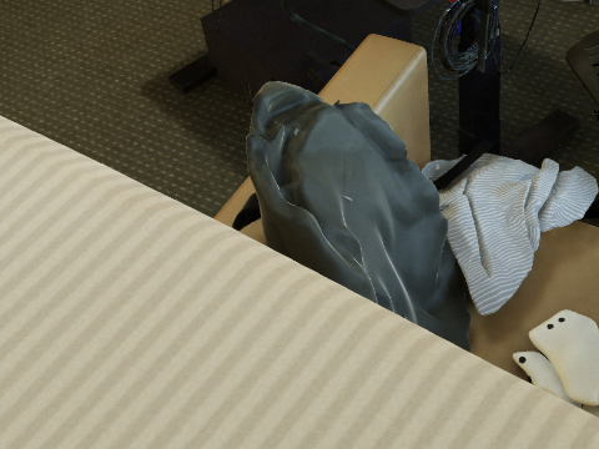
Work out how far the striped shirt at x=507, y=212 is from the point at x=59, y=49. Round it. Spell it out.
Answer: one hundred sixty-four centimetres
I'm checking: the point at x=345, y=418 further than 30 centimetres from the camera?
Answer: yes
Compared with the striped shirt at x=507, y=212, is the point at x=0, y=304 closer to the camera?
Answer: yes
